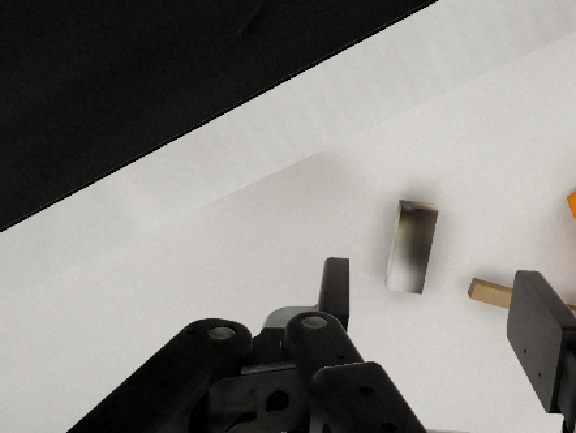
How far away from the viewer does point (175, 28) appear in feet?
3.058

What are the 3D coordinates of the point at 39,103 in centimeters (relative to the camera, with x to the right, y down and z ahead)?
(-40.9, -18.9, 99.6)

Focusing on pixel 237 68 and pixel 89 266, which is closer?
pixel 89 266

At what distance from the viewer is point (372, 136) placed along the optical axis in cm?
20.4

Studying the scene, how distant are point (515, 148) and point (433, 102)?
0.115 feet

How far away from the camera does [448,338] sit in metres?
0.225

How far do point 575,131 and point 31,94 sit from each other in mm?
970

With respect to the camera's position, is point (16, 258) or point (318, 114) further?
point (16, 258)

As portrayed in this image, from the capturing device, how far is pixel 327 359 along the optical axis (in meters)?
0.105

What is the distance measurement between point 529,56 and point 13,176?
1015mm

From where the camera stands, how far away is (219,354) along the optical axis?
10.7 centimetres

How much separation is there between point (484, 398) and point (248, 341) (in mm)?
158

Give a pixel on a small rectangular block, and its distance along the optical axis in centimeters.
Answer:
(416, 251), 20.6 centimeters

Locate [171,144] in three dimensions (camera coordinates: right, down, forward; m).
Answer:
(-0.042, -0.027, 0.214)

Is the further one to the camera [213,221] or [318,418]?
[213,221]

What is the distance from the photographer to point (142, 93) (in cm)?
97.1

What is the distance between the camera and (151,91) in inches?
38.12

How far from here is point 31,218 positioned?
22.9 cm

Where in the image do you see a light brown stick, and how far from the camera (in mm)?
(498, 298), 211 mm
